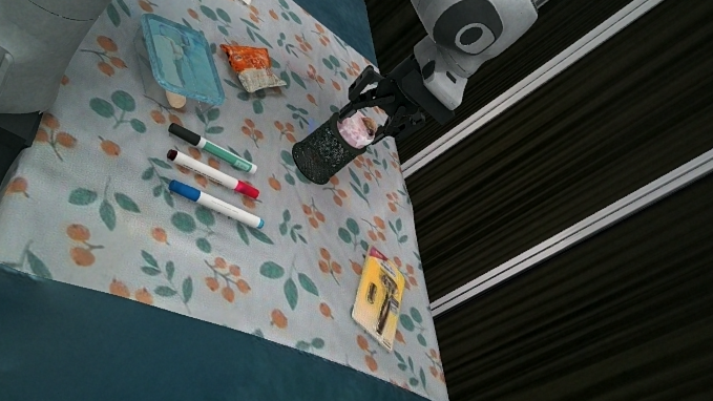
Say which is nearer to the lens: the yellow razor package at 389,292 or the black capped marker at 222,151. the black capped marker
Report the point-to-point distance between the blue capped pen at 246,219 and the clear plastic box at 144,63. 260 millimetres
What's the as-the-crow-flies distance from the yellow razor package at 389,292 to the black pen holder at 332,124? 296 millimetres
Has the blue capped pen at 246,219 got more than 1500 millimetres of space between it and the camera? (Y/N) N
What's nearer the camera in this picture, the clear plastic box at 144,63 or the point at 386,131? the clear plastic box at 144,63
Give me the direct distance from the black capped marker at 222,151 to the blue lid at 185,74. 120 millimetres
